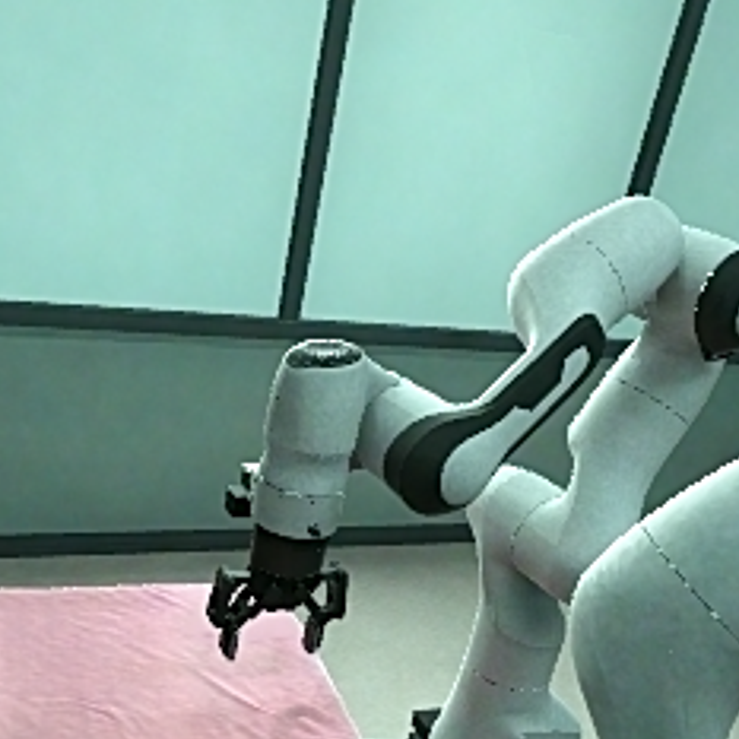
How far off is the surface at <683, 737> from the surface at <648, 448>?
61.6 centimetres
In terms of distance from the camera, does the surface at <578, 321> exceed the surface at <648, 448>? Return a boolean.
False
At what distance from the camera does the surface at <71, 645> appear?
128.4 centimetres
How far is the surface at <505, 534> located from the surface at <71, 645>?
65.3 centimetres
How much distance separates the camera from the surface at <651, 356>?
110.9 centimetres
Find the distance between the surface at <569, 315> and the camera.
91.5 centimetres
